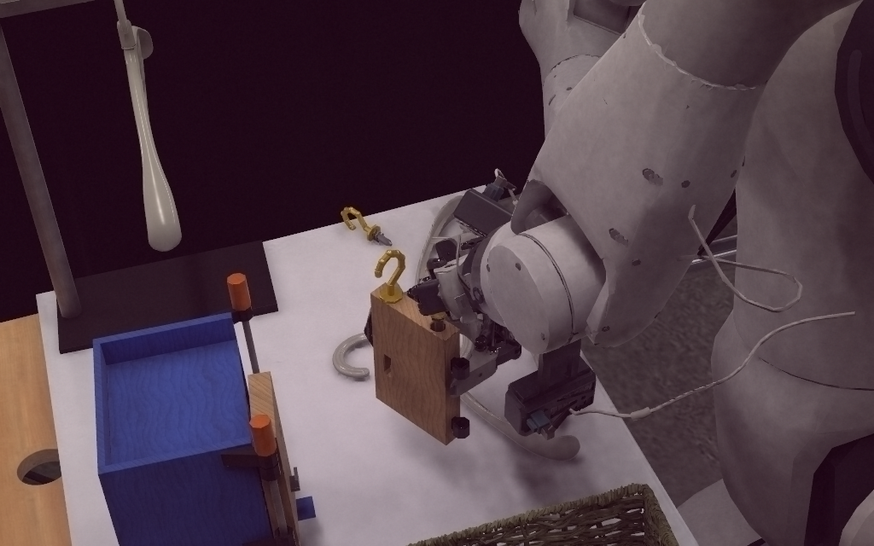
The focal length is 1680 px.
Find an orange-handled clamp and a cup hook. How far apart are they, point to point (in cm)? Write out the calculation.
Orange-handled clamp: pixel (259, 438), depth ≈ 123.0 cm
Cup hook: pixel (391, 292), depth ≈ 135.8 cm
Gap across the image ≈ 14.1 cm
Depth gap = 135.8 - 123.0 = 12.8 cm
Total distance = √(gap across the image² + depth gap²) = √(14.1² + 12.8²) = 19.0 cm
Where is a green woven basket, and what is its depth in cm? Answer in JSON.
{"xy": [662, 537], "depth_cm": 121.8}
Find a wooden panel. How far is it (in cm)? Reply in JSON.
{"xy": [425, 374], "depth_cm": 137.3}
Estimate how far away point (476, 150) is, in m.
2.868
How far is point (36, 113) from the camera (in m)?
2.541
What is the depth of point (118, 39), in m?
2.582
